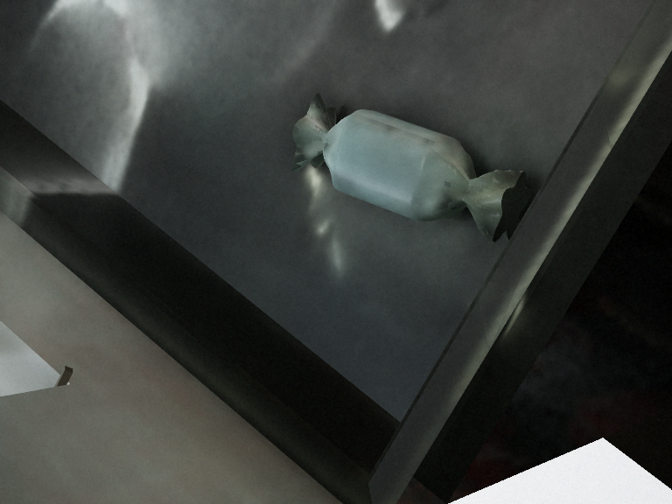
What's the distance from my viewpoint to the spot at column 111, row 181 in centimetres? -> approximately 62.0 cm
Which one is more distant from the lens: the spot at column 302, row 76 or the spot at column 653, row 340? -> the spot at column 653, row 340
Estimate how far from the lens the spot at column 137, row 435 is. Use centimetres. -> approximately 48.0 cm
